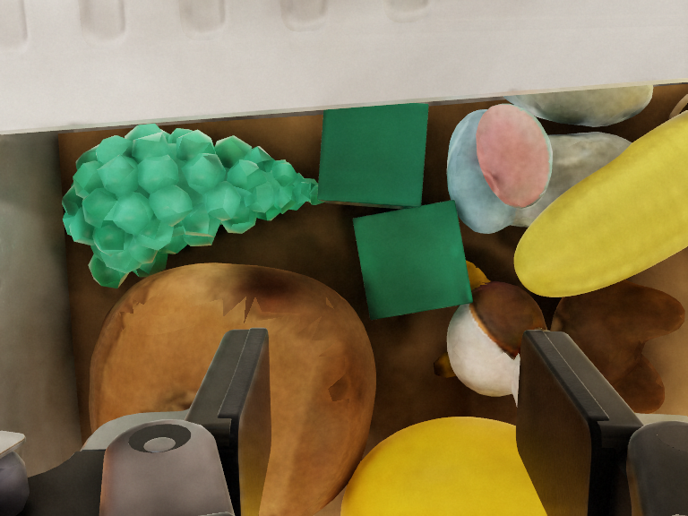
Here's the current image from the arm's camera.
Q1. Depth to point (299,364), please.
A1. The camera is 18.6 cm from point (299,364).

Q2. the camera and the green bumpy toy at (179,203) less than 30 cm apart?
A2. Yes.

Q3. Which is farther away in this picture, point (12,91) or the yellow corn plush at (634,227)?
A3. The yellow corn plush at (634,227), I'd say.

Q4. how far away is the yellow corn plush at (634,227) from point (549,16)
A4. Approximately 8.0 cm.

